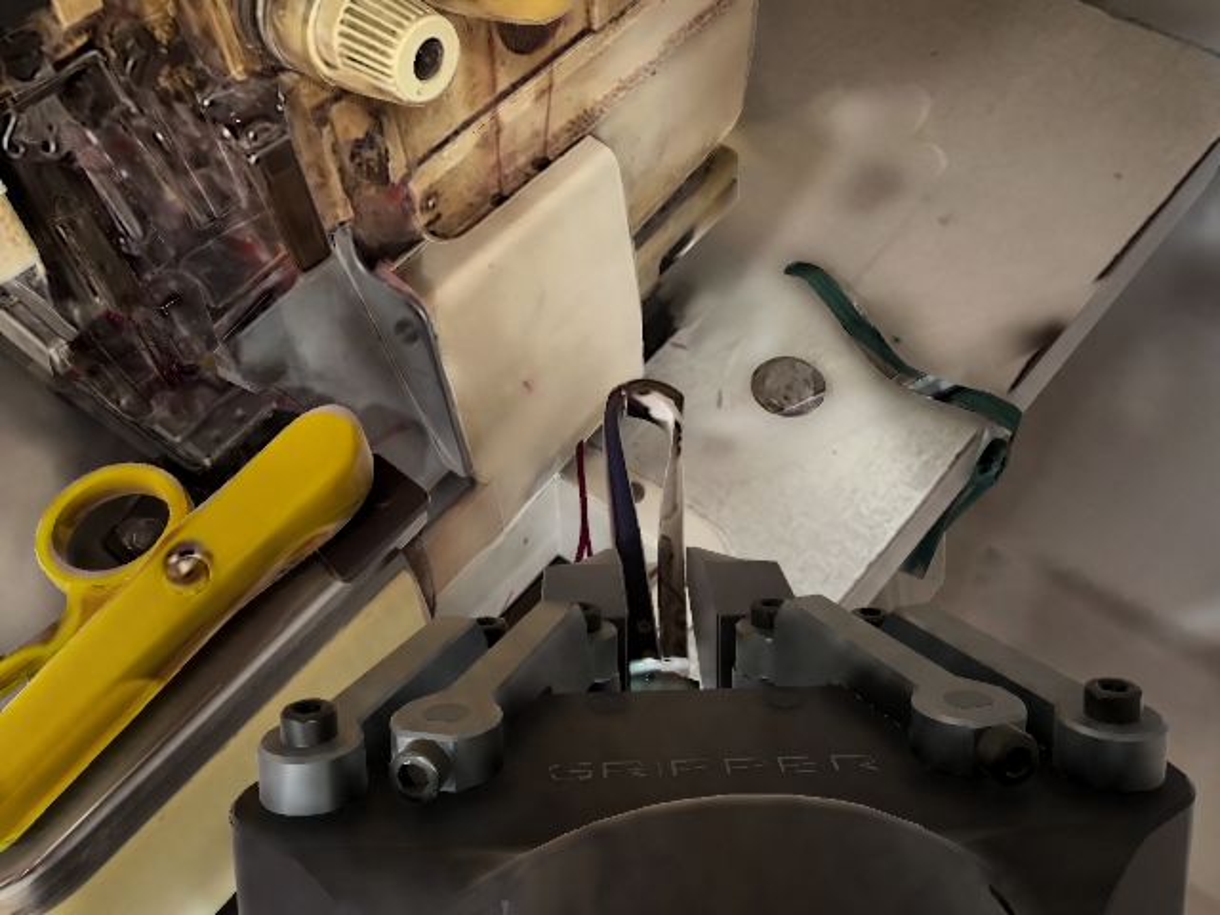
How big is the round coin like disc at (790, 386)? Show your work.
True size: about 2.2 cm
Opposite edges: (751, 386), (825, 386)
Size in pixels = 825 - 751 = 74 px
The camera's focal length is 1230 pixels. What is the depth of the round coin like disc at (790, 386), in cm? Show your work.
Distance from the camera = focal length * true size / size in pixels = 1230 * 2.2 / 74 = 36.6 cm
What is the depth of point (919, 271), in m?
0.396
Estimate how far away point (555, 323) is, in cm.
30.7
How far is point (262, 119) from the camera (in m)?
0.221
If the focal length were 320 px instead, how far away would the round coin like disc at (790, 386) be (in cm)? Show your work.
Distance from the camera = focal length * true size / size in pixels = 320 * 2.2 / 74 = 9.5 cm
